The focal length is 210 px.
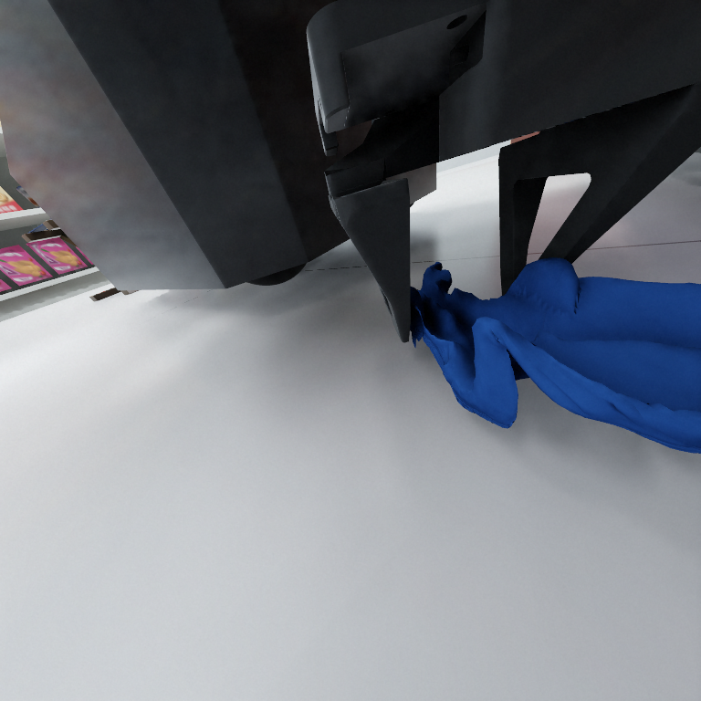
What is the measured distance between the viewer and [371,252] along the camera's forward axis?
0.07 meters

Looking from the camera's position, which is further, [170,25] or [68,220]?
[68,220]

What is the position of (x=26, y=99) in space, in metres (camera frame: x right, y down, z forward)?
(-0.285, -0.221, 0.187)

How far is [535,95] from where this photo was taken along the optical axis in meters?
0.05

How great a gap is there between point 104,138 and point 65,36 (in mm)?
50

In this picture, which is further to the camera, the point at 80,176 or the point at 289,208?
the point at 80,176

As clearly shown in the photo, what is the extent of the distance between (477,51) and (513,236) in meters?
0.08

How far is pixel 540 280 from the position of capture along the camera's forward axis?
89 millimetres

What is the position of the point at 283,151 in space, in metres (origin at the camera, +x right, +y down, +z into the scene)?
(-0.055, -0.164, 0.175)

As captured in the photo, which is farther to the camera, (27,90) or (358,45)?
(27,90)

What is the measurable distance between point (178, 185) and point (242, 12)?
0.375ft

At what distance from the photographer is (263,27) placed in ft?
0.49

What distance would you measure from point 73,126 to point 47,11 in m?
0.08

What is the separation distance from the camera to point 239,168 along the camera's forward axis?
167 millimetres

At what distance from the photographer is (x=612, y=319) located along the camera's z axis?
0.08 metres

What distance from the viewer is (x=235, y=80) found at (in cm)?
14.4

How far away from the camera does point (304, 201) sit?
0.653 feet

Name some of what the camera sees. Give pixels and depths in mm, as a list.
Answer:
- blue cloth (655, 379): 42 mm
